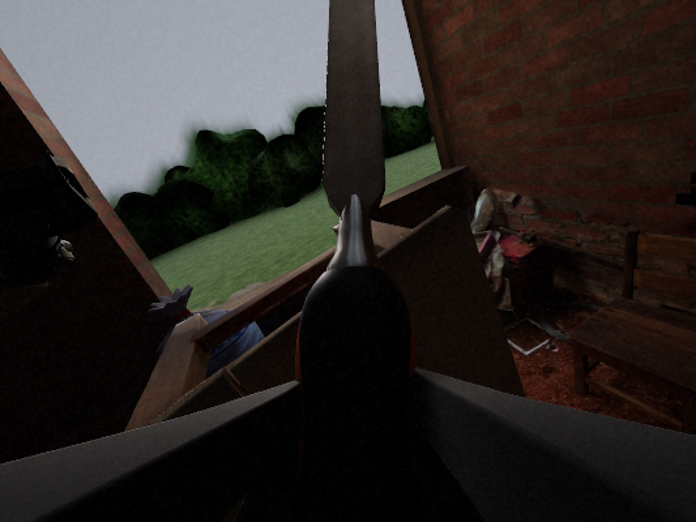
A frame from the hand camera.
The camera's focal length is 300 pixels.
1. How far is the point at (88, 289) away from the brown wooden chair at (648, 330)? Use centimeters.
226.9
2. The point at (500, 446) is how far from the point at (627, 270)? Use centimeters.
148.3
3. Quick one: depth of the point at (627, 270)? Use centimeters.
105.5
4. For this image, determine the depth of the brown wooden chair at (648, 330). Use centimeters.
95.0
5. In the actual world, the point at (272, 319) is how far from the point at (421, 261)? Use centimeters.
168.3
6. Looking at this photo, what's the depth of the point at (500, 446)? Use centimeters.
2.3
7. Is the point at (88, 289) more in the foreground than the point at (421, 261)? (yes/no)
No
